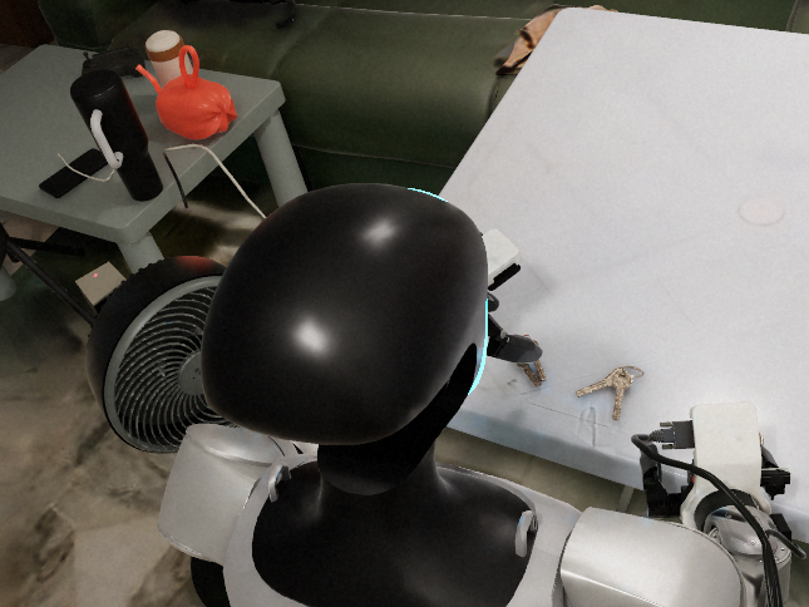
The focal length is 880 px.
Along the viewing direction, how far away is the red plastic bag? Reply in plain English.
The z-distance from the camera to the red plastic bag is 1.84 metres.

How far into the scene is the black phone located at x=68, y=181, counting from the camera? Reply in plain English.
Judging by eye, the black phone located at x=68, y=181 is 1.89 metres from the camera.

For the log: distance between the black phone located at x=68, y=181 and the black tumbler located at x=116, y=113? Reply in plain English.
As the crow flies, the black phone located at x=68, y=181 to the black tumbler located at x=116, y=113 is 0.31 metres.

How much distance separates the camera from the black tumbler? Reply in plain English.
The distance between the camera and the black tumbler comes out to 1.65 metres.

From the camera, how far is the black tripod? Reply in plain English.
Looking through the camera, the black tripod is about 2.11 metres away.

